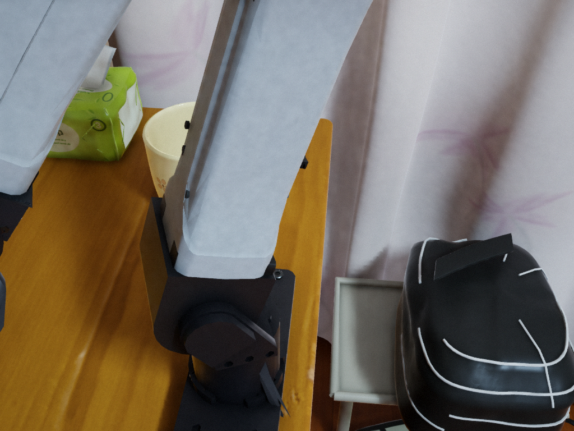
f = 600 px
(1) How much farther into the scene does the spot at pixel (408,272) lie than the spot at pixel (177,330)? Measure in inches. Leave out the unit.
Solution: 23.1
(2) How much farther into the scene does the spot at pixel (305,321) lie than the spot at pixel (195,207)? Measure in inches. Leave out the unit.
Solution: 8.2
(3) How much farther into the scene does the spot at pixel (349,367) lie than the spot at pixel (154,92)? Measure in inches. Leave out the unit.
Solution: 6.4
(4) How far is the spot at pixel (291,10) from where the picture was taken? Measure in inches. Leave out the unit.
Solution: 9.5
